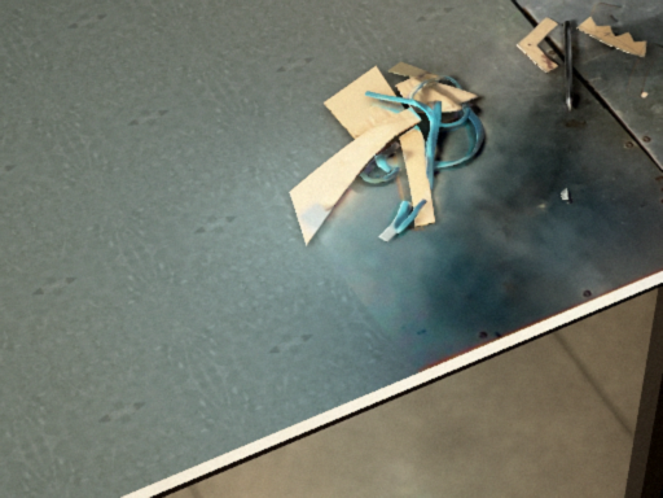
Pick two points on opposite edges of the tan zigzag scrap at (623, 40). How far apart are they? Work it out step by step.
Real size ≈ 8.2 cm
Edges: (581, 23), (646, 50)
Size in the image = √((646 - 581)² + (50 - 23)²) = 70 px
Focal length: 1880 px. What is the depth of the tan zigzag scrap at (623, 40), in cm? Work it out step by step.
Depth = focal length · real size / size in the image = 1880 · 8.2 / 70 = 220.2 cm
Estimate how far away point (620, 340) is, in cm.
292.6
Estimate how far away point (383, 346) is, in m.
1.85
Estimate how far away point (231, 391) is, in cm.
181.8
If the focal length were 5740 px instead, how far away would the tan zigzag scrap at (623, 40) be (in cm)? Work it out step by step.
Depth = focal length · real size / size in the image = 5740 · 8.2 / 70 = 672.4 cm
